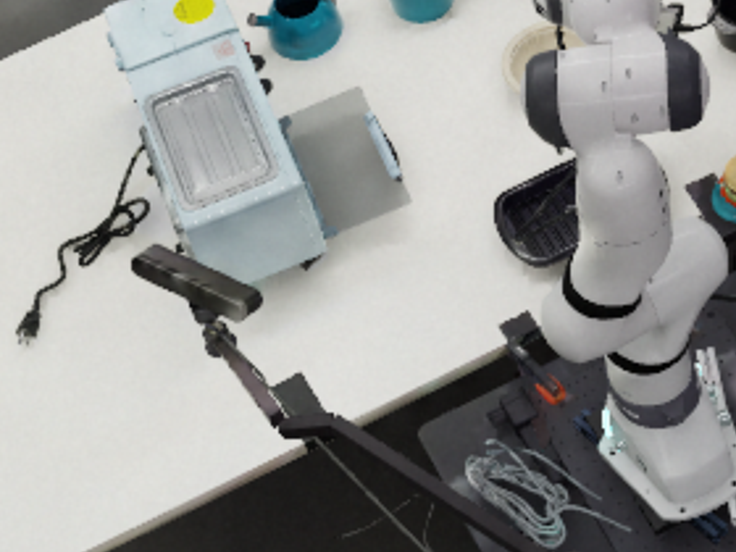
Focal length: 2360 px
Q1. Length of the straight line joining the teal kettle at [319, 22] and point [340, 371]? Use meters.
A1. Between the teal kettle at [319, 22] and point [340, 371], the distance is 0.61 metres.

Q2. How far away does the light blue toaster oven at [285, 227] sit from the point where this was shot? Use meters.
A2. The camera is separated from the light blue toaster oven at [285, 227] by 3.38 metres.

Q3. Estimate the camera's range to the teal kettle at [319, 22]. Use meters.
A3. The depth of the teal kettle at [319, 22] is 3.67 metres.

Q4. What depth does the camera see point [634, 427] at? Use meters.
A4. Point [634, 427] appears at a camera distance of 3.11 metres.

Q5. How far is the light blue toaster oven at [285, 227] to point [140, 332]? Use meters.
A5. The real-world distance between the light blue toaster oven at [285, 227] and point [140, 332] is approximately 0.28 metres.

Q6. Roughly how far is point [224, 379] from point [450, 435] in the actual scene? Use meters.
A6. Measured in 3D, the distance from point [224, 379] to point [450, 435] is 0.34 metres.

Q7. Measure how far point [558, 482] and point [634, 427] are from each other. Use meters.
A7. A straight line from point [558, 482] to point [634, 427] would be 0.17 metres long.

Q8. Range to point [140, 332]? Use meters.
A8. The distance from the camera to point [140, 332] is 3.48 metres.

